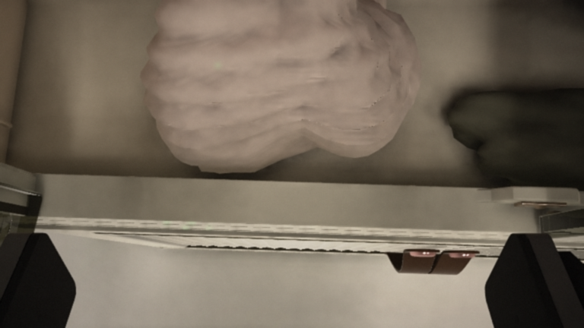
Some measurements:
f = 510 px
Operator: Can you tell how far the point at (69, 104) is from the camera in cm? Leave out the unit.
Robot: 24.4
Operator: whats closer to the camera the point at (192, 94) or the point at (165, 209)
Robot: point at (192, 94)
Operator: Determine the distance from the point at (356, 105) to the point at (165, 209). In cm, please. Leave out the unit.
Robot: 8.4
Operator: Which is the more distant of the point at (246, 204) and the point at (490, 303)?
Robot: point at (246, 204)
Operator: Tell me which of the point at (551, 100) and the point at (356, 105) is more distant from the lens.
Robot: point at (551, 100)
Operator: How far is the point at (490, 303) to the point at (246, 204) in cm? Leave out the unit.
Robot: 11.0
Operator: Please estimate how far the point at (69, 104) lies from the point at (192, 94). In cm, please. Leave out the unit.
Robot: 10.7
